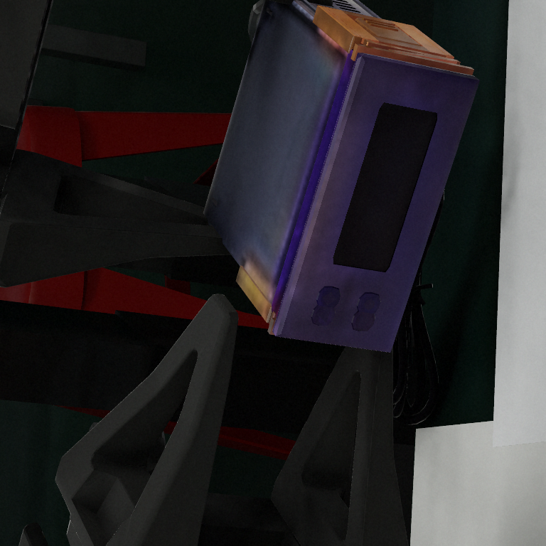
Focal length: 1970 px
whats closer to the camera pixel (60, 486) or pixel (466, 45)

pixel (60, 486)

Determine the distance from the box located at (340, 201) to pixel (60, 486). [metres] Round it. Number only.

0.13

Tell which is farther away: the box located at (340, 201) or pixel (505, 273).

pixel (505, 273)

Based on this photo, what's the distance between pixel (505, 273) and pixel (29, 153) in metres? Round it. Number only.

0.16

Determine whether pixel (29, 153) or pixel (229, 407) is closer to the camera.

pixel (29, 153)

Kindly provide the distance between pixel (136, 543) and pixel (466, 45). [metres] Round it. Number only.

0.25

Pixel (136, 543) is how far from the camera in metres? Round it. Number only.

0.51

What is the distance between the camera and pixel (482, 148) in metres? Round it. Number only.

0.66

